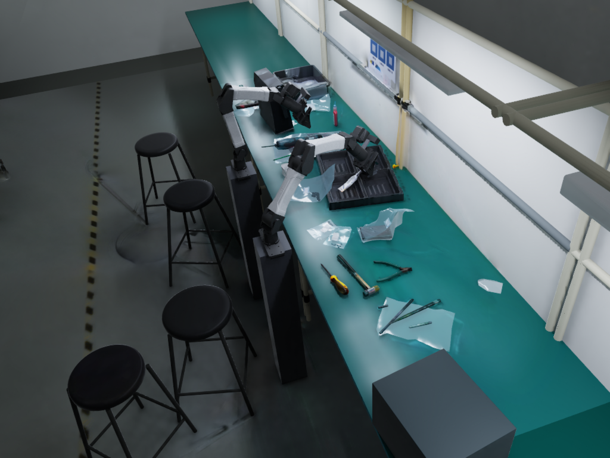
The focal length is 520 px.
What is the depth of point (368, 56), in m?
2.797
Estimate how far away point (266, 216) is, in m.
2.192
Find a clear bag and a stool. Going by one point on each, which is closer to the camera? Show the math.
Clear bag: pixel (438, 333), depth ≈ 180.0 cm
Stool: pixel (193, 195), depth ≈ 314.5 cm
Compare the depths: 180.0 < 314.5
Closer to the camera: clear bag
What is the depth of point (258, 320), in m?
3.129
